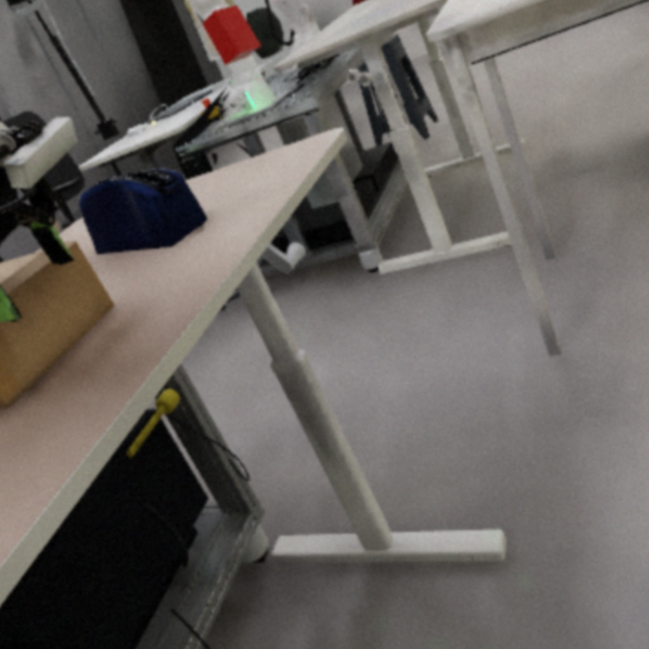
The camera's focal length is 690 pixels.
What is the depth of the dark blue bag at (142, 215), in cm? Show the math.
Physical size ≈ 10.7 cm
Opposite edges: (132, 172), (151, 248)
Apparent size = √((151 - 132)² + (248 - 172)²) = 78 px
Depth = focal length · physical size / apparent size = 690 · 10.7 / 78 = 94.7 cm
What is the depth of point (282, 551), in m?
1.566
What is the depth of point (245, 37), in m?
2.215
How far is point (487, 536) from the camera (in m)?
1.365
